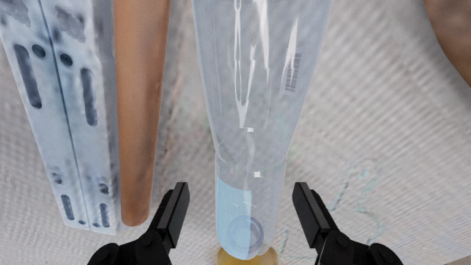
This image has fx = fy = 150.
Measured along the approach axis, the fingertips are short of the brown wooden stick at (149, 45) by 0.4 inches.
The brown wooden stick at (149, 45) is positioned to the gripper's left.
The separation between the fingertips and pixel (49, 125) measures 6.5 inches.
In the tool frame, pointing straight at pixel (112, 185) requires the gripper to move down.
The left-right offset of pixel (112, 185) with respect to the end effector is 5.2 inches left.
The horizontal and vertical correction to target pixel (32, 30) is 5.1 inches left and 4.3 inches up.
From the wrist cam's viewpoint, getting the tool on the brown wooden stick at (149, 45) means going up.
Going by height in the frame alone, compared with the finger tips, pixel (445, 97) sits higher.
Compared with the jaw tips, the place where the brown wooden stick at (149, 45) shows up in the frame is higher.
